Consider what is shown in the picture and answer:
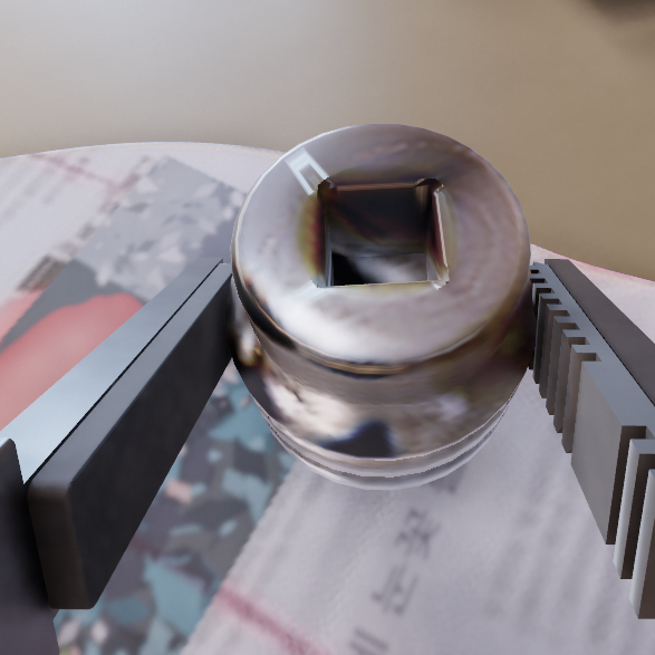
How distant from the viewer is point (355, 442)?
0.079 meters

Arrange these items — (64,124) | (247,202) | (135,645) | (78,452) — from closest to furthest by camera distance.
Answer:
(78,452), (247,202), (135,645), (64,124)

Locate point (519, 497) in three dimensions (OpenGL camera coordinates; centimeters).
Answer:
(3.5, -3.0, -11.6)

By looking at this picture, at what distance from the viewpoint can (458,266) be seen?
70mm

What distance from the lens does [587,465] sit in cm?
6.1

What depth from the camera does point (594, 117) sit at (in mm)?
161

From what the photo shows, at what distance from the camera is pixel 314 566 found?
0.115m

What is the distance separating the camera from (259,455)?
0.125m

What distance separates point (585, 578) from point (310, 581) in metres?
0.047

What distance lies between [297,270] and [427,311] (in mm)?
15

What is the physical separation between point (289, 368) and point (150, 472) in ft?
0.062

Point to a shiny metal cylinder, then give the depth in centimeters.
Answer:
(431, 261), 8.1 centimeters

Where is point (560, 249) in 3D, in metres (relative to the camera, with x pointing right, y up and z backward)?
(0.055, 0.018, -0.146)

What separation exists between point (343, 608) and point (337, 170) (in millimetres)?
75

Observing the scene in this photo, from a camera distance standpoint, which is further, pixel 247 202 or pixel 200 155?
pixel 200 155

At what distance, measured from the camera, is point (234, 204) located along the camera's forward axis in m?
0.150

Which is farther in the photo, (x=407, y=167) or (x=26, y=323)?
(x=26, y=323)

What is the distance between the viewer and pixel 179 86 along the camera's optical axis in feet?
0.586
